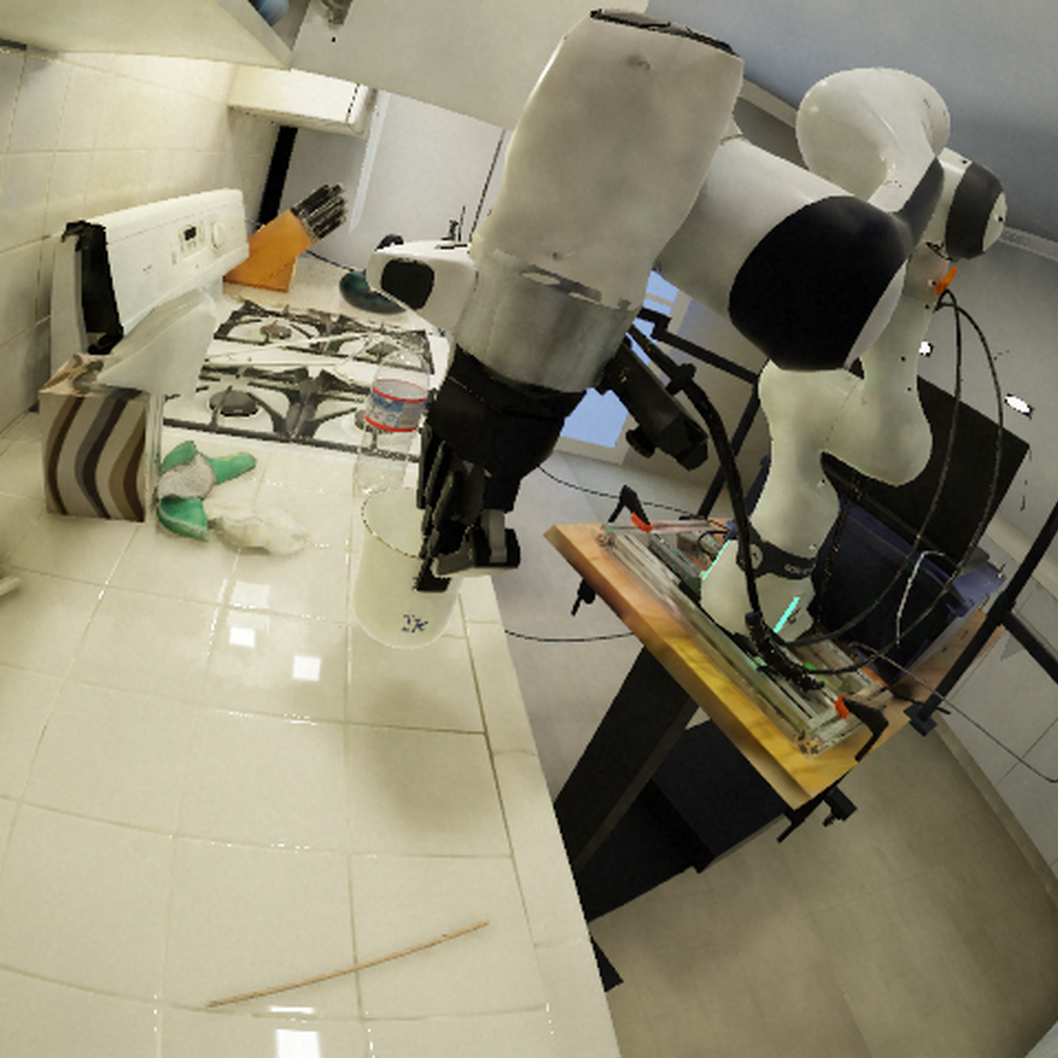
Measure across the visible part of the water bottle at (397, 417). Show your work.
Real span ≈ 6.3 cm
Edges: (366, 409), (420, 423)
Span in pixels = sqrt((420 - 366)^2 + (423 - 409)^2) = 56 px
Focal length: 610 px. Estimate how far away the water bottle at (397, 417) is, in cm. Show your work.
Depth = focal length * real span / span in pixels = 610 * 6.3 / 56 = 68.6 cm
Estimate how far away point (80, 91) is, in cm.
45.6
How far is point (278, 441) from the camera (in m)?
0.765
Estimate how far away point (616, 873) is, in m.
1.227
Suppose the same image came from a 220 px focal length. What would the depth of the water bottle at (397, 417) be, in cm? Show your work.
Depth = focal length * real span / span in pixels = 220 * 6.3 / 56 = 24.8 cm
